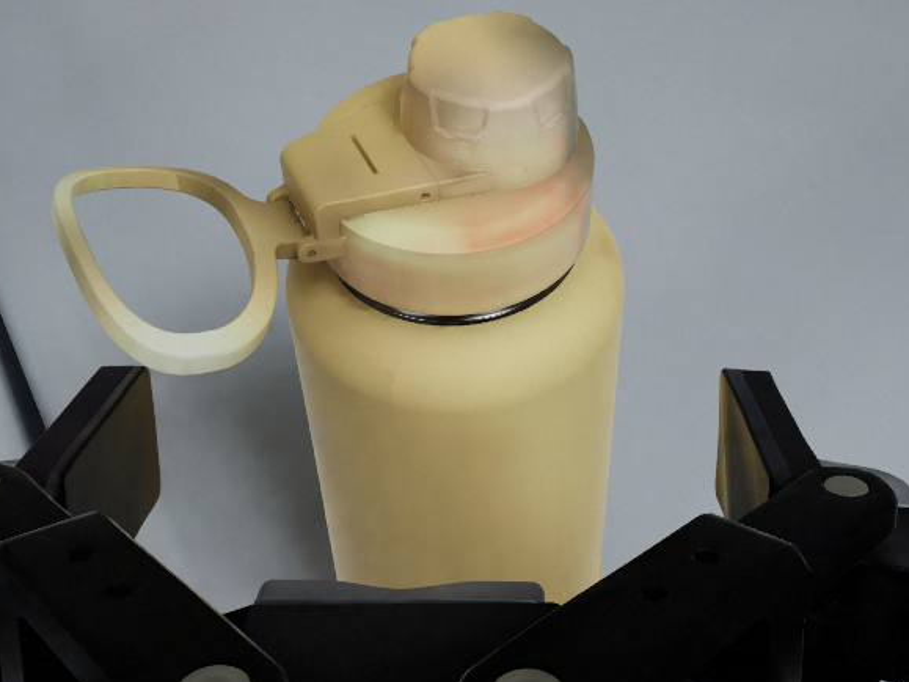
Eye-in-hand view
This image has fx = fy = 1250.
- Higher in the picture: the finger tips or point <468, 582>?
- the finger tips
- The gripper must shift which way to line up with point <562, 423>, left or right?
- right
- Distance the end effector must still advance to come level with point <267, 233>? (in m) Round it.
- 0.09 meters
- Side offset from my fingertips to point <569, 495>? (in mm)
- 27 millimeters right
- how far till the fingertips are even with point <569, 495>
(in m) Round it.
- 0.13 meters
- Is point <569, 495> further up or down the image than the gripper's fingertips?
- down
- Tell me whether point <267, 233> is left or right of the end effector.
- left
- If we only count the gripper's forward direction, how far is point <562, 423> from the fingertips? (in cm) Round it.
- 11 centimeters
